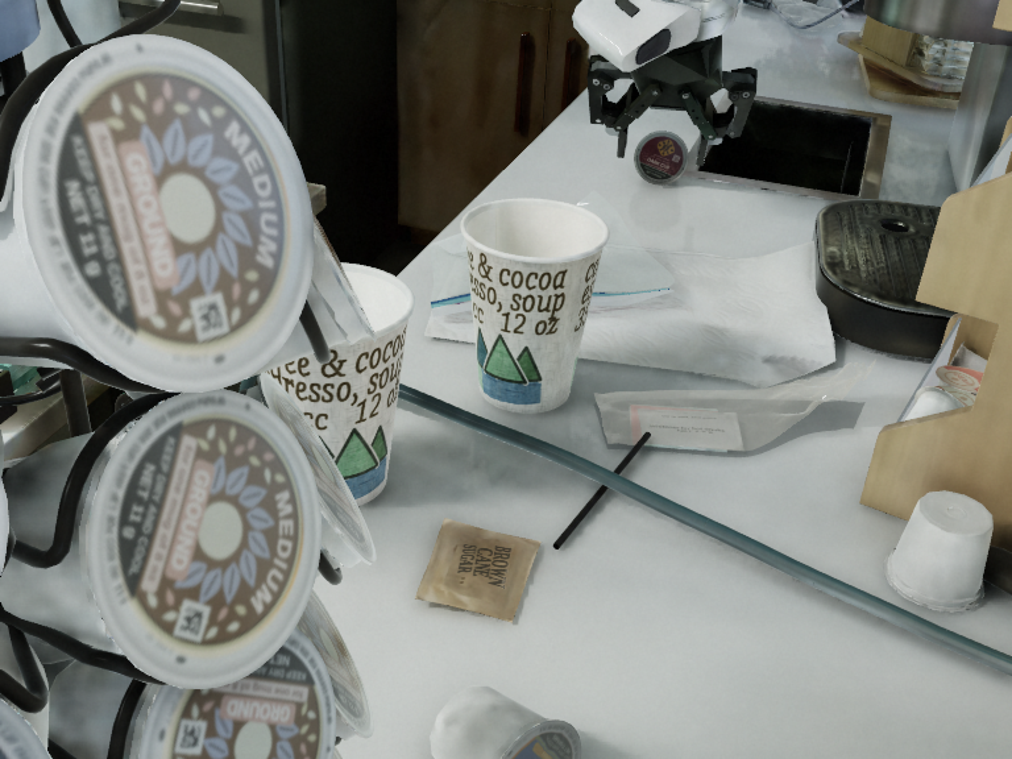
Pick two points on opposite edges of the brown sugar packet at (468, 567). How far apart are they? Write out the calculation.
Actual size ~ 5.0 cm
Edge pixels: (431, 558), (526, 582)
Size in the image = sqrt((526 - 431)**2 + (582 - 558)**2) = 98 px
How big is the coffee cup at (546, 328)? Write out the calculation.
Actual size ~ 13.1 cm
Edge pixels: (531, 199), (556, 407)
Size in the image = sqrt((556 - 531)**2 + (407 - 199)**2) = 209 px
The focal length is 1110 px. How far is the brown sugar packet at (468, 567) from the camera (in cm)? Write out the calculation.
Distance = focal length * actual size / size in the image = 1110 * 5.0 / 98 = 56.6 cm
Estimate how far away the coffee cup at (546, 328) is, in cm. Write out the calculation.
Distance = focal length * actual size / size in the image = 1110 * 13.1 / 209 = 69.6 cm
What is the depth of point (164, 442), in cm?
18.2
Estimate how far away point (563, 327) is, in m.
0.660
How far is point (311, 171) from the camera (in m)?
2.389
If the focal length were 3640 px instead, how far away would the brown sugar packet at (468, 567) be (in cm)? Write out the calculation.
Distance = focal length * actual size / size in the image = 3640 * 5.0 / 98 = 185.7 cm
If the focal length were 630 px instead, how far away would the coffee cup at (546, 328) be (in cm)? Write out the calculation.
Distance = focal length * actual size / size in the image = 630 * 13.1 / 209 = 39.5 cm
